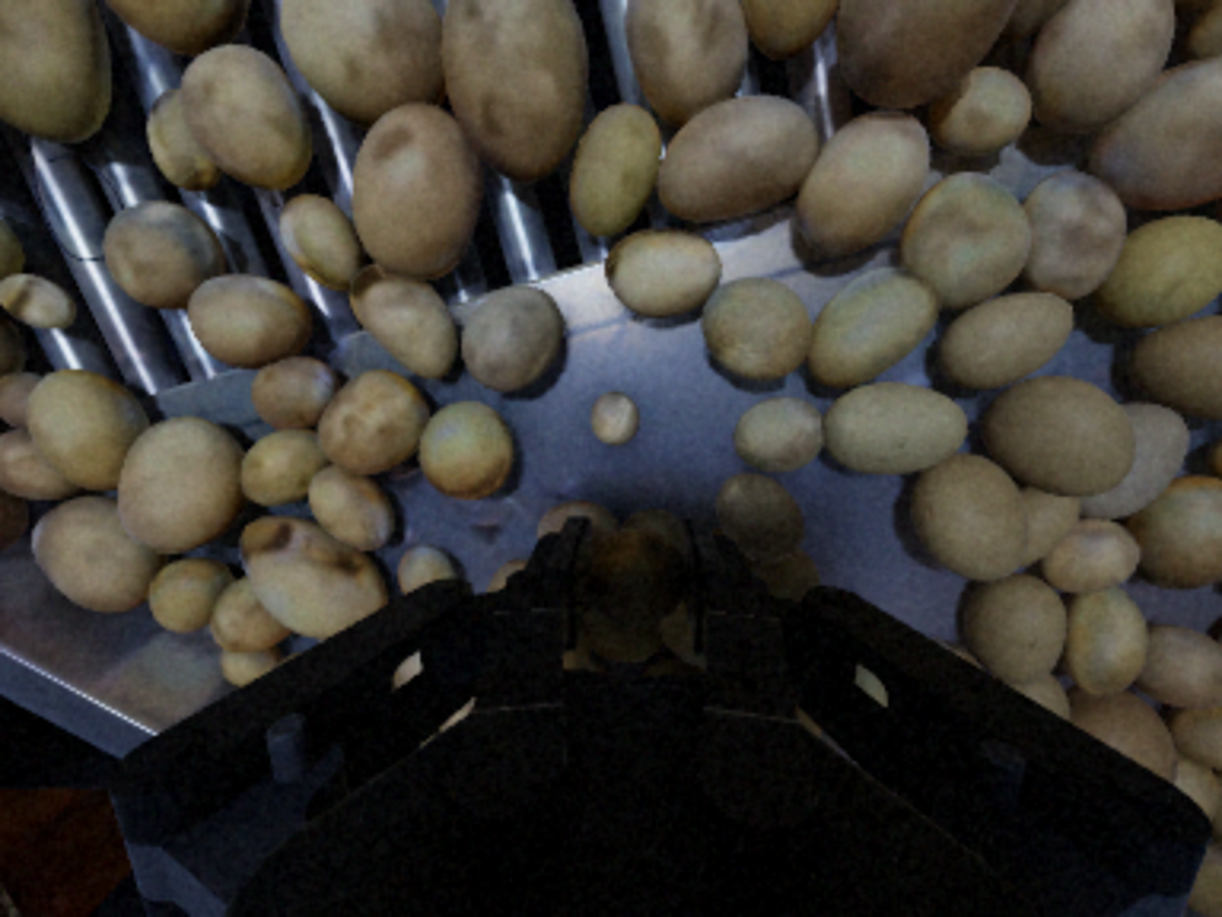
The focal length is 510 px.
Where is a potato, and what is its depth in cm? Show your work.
Pixel: (240, 81)
Edge pixels: (197, 144), (299, 93)
Size in pixels = √((299 − 197)² + (144 − 93)²) = 114 px
Real size ≈ 3.9 cm
Depth = focal length × real size ÷ size in pixels = 510 × 3.9 ÷ 114 = 17.4 cm
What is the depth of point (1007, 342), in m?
0.171
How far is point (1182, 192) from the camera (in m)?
0.161
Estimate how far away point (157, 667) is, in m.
0.238
